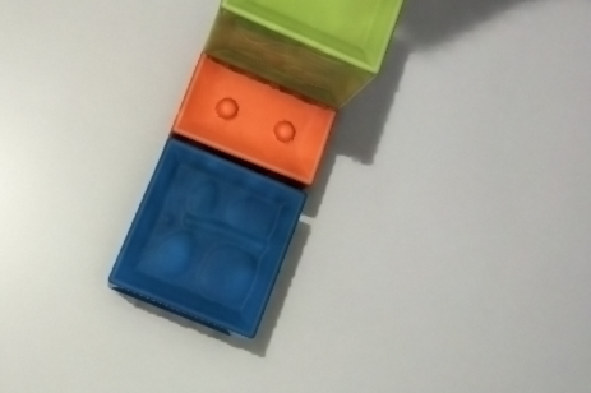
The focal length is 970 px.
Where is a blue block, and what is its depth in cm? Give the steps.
Location: (232, 221)
Endpoints: (178, 315), (238, 164)
Apparent size = sqrt((238 - 178)^2 + (315 - 164)^2) = 162 px
True size ≈ 5.5 cm
Distance = focal length * true size / apparent size = 970 * 5.5 / 162 = 32.9 cm
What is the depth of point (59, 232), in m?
0.38
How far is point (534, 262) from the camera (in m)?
0.41
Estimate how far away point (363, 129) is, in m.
0.41
